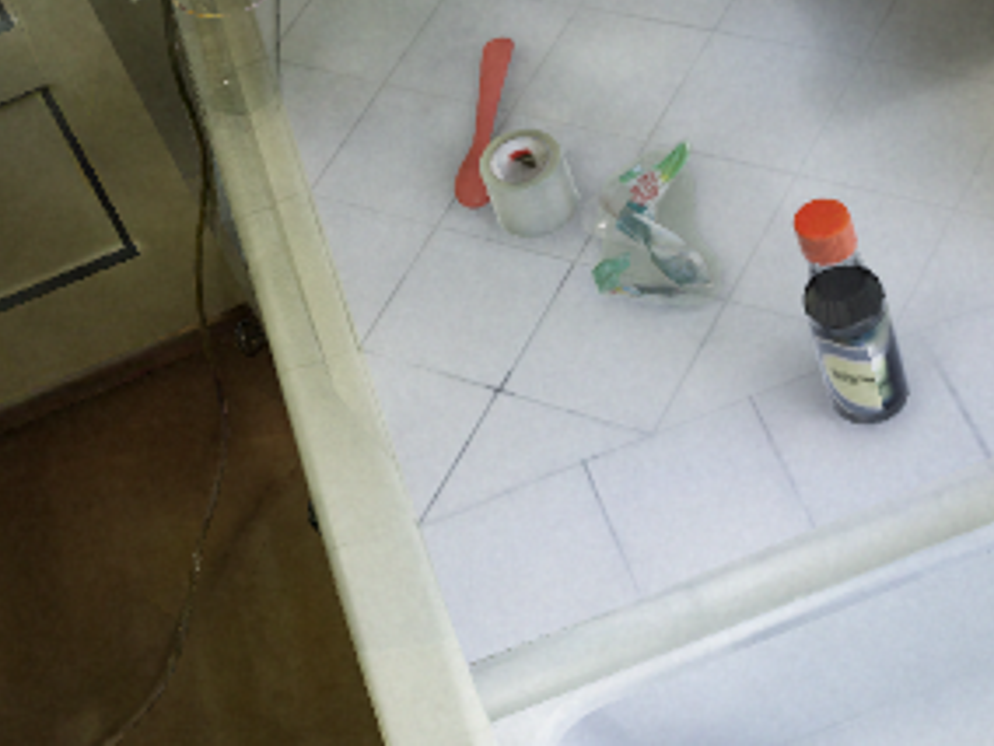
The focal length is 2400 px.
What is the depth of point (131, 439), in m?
2.812
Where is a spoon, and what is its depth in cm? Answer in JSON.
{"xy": [491, 64], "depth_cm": 171.5}
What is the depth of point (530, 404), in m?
1.504
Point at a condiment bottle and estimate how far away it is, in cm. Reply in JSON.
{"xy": [845, 330], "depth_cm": 134.2}
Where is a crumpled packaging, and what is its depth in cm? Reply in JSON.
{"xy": [642, 271], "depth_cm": 153.6}
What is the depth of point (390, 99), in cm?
173.7
